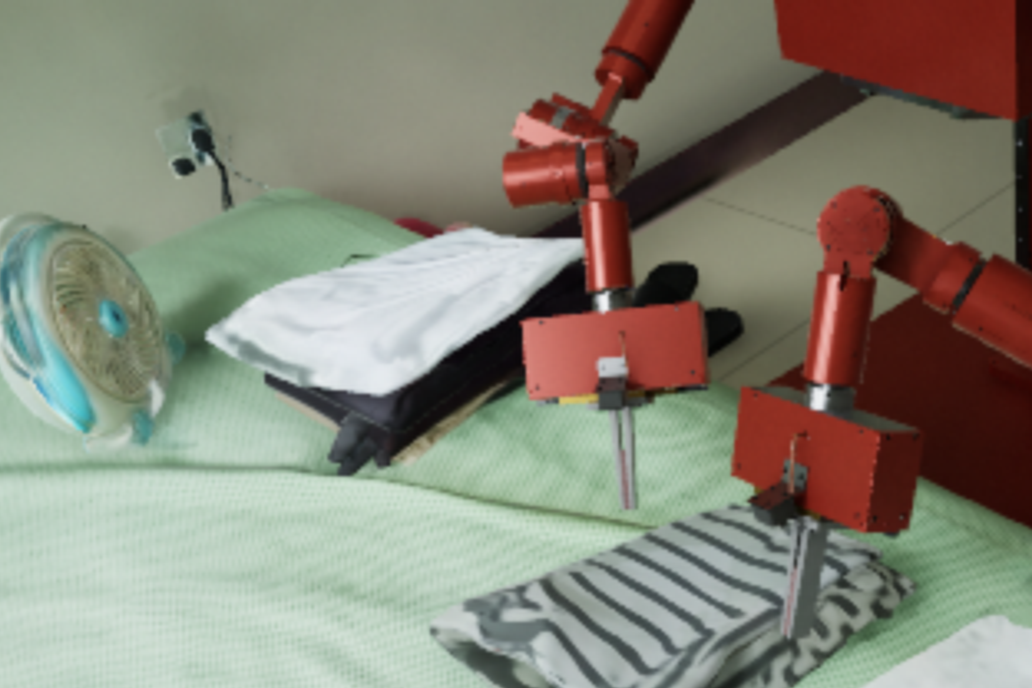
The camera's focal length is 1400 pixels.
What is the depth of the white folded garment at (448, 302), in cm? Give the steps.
True span ≈ 35.2 cm
Edges: (246, 363), (562, 269)
Span in pixels = √((562 − 246)² + (363 − 269)²) = 330 px
Depth = focal length × true span / span in pixels = 1400 × 35.2 / 330 = 149.3 cm
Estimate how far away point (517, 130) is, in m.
1.51
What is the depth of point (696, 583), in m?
1.19
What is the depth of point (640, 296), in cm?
246.3
